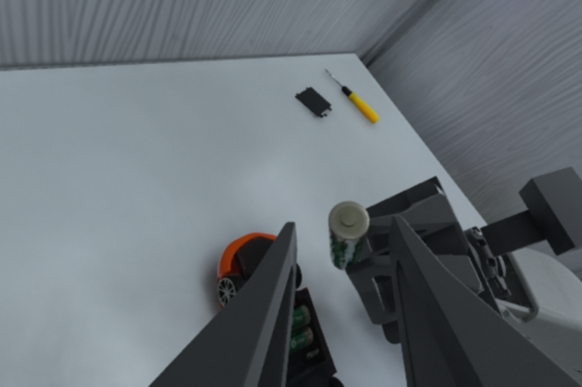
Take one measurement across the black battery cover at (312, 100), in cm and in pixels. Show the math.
Actual size ≈ 4.7 cm
Edges: (302, 91), (325, 111)
Size in pixels = sqrt((325 - 302)^2 + (111 - 91)^2) = 30 px
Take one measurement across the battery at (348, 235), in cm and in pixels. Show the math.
Actual size ≈ 1.3 cm
Edges: (328, 235), (366, 235)
Size in pixels = 366 - 328 = 38 px
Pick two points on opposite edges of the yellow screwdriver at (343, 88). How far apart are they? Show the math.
Actual size ≈ 13.7 cm
Edges: (324, 69), (376, 121)
Size in pixels = sqrt((376 - 324)^2 + (121 - 69)^2) = 74 px
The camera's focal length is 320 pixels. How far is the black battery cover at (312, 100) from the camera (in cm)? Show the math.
Distance = focal length * actual size / size in pixels = 320 * 4.7 / 30 = 50.1 cm
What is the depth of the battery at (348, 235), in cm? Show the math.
Distance = focal length * actual size / size in pixels = 320 * 1.3 / 38 = 10.9 cm
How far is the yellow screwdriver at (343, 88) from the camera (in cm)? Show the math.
Distance = focal length * actual size / size in pixels = 320 * 13.7 / 74 = 59.2 cm
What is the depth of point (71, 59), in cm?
28.8
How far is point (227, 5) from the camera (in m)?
0.365
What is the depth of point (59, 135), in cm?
25.2
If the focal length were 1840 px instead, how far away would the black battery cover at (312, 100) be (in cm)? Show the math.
Distance = focal length * actual size / size in pixels = 1840 * 4.7 / 30 = 288.3 cm
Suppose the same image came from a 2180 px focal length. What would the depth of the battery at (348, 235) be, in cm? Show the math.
Distance = focal length * actual size / size in pixels = 2180 * 1.3 / 38 = 74.6 cm
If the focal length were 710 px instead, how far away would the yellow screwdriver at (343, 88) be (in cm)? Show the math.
Distance = focal length * actual size / size in pixels = 710 * 13.7 / 74 = 131.4 cm
